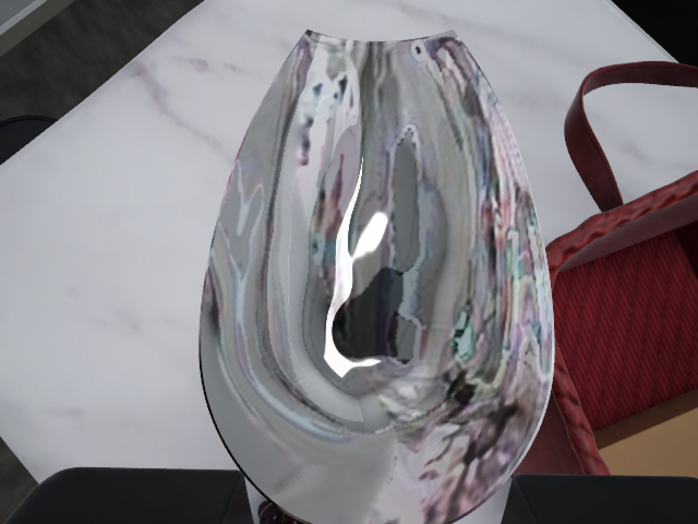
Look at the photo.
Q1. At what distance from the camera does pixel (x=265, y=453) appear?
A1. 14.0 cm

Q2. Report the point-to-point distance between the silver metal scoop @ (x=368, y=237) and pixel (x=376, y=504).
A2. 9.7 cm

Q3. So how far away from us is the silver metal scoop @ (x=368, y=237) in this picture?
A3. 19.0 cm

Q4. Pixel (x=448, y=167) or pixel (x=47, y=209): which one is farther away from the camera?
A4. pixel (x=47, y=209)

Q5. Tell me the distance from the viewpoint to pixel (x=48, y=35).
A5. 116.3 cm

